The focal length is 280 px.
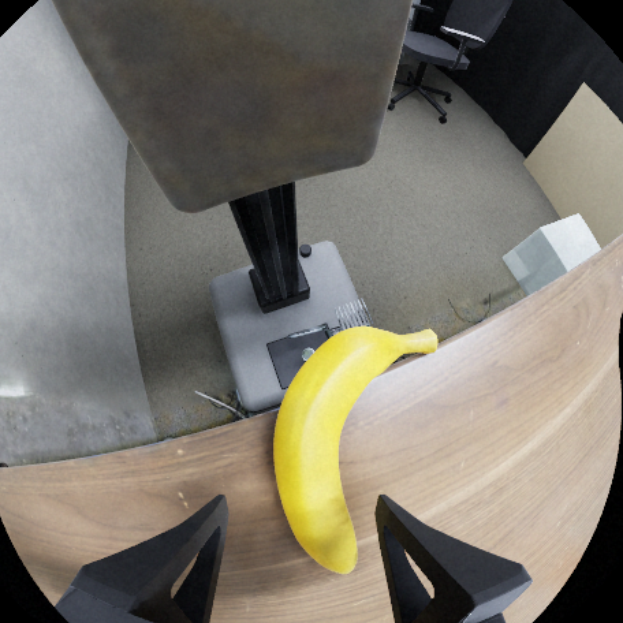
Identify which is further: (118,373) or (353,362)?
(118,373)

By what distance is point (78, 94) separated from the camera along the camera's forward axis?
0.74 m

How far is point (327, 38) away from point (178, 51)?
2.72 inches

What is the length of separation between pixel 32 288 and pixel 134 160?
125.2cm

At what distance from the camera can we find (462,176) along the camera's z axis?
1.32 metres

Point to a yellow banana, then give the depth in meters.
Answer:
(317, 454), 0.128 meters

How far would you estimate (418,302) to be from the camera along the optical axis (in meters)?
1.11

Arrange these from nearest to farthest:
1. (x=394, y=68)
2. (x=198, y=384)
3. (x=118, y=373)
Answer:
1. (x=394, y=68)
2. (x=118, y=373)
3. (x=198, y=384)

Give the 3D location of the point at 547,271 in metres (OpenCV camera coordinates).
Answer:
(1.069, -0.181, 0.947)

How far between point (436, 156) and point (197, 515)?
178.6 centimetres

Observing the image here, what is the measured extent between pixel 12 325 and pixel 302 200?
120.7 cm

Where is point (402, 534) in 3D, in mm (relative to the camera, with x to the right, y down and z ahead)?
(32, 77, 72)

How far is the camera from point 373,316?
1.09m

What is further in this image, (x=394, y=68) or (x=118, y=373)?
(x=118, y=373)

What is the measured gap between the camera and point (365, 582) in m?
0.13

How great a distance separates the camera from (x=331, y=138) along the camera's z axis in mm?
160

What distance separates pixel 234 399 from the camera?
990 mm

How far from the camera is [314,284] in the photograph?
906 mm
